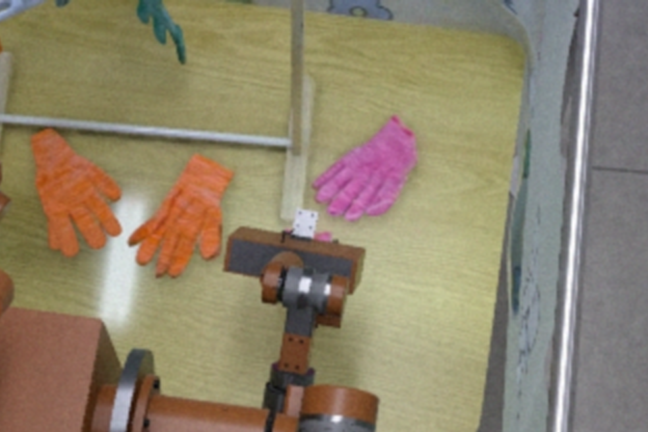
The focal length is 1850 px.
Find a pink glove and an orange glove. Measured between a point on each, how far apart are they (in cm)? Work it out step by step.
Pink glove: pixel (385, 169), depth ≈ 253.3 cm
Orange glove: pixel (79, 190), depth ≈ 253.7 cm
Offset across the image ≈ 41.9 cm
Depth offset = 253.7 − 253.3 = 0.4 cm
Distance = √(offset across the image² + depth offset²) = √(41.9² + 0.4²) = 41.9 cm
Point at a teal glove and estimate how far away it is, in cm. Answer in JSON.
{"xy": [146, 9], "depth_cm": 247.6}
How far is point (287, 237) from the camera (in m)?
2.249
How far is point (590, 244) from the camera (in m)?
3.288
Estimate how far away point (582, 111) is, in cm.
143.9
